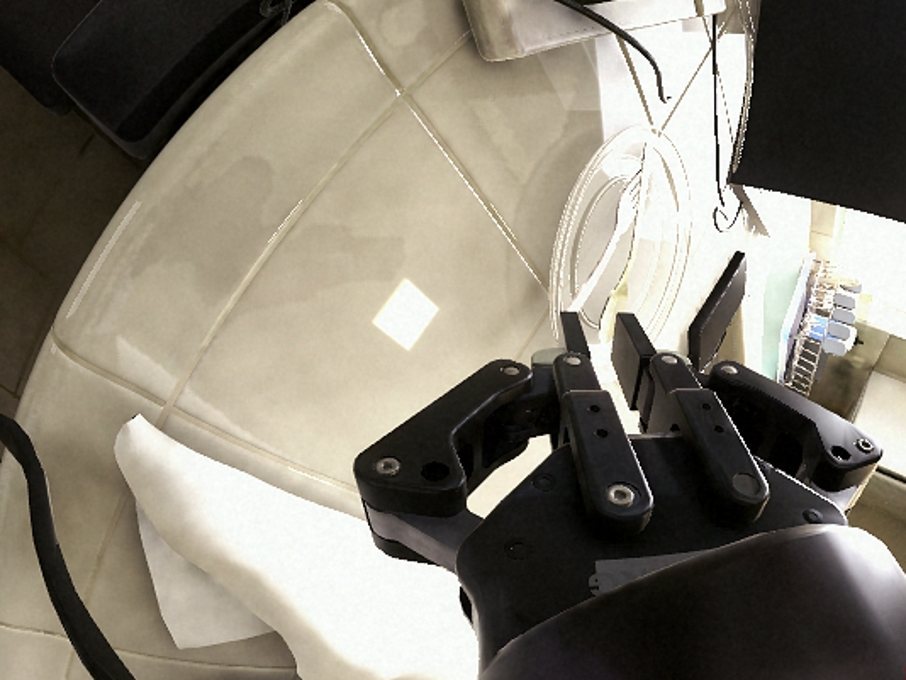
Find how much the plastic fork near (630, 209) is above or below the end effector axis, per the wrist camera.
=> Up by 28 millimetres
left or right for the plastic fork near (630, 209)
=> Right
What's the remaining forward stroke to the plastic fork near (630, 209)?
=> 145 millimetres
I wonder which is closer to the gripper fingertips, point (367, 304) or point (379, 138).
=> Point (367, 304)
